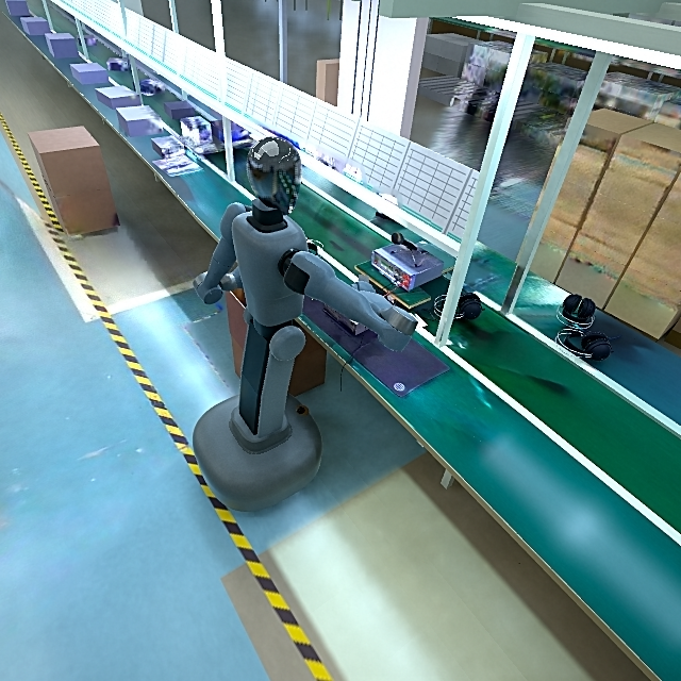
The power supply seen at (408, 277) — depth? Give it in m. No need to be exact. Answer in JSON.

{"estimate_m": 2.2}

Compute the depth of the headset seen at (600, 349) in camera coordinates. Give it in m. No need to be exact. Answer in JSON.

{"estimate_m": 2.0}

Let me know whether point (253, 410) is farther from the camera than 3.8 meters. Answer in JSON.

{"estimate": false}

